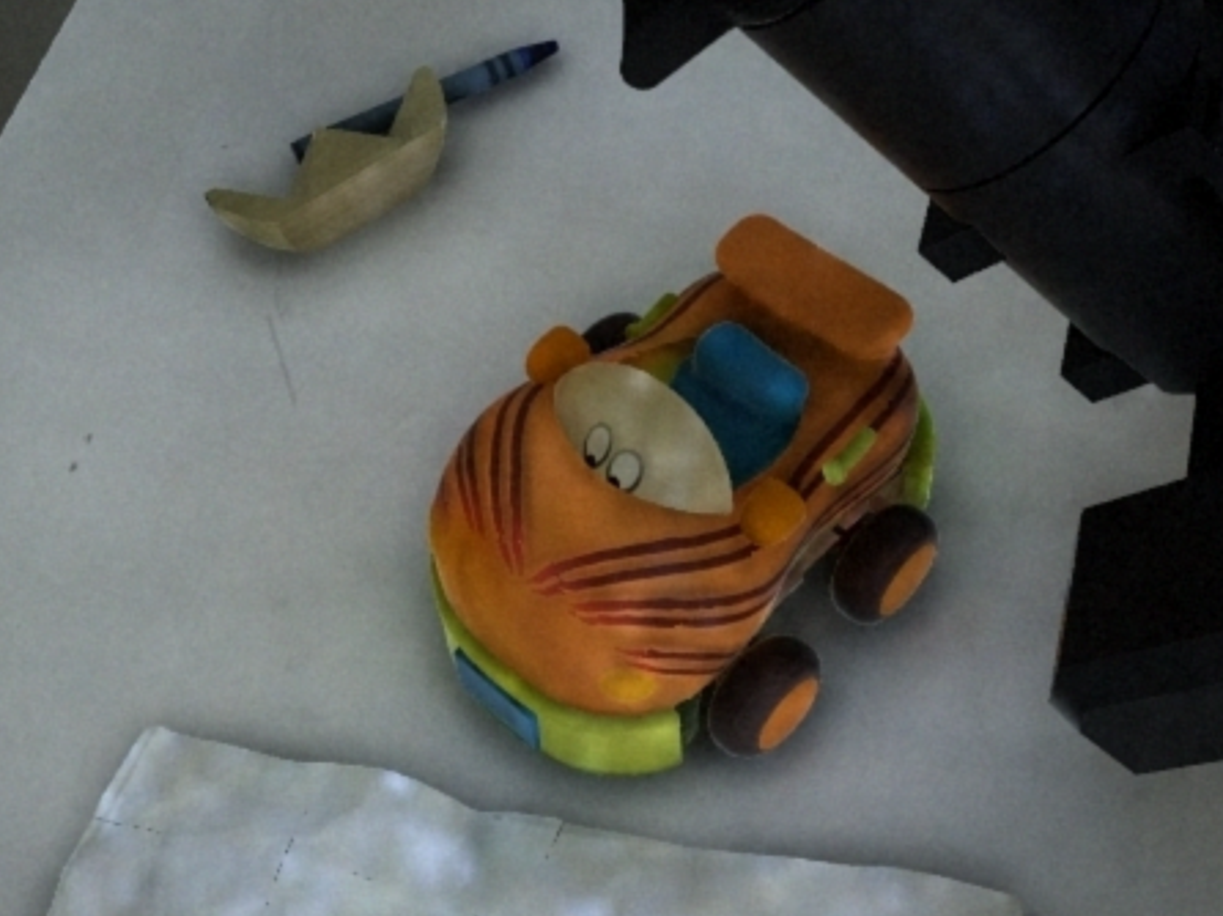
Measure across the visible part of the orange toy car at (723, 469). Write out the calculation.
True size ≈ 12.6 cm
Endpoints: (499, 723), (885, 286)
Size in pixels = √((885 - 499)² + (723 - 286)²) = 583 px
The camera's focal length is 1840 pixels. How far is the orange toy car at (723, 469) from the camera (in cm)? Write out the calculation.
Distance from the camera = focal length · true size / size in pixels = 1840 · 12.6 / 583 = 39.8 cm
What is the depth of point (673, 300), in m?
0.423
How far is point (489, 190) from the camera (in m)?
0.515
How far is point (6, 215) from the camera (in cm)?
53.1
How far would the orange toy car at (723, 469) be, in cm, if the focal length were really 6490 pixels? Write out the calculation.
Distance from the camera = focal length · true size / size in pixels = 6490 · 12.6 / 583 = 140.3 cm
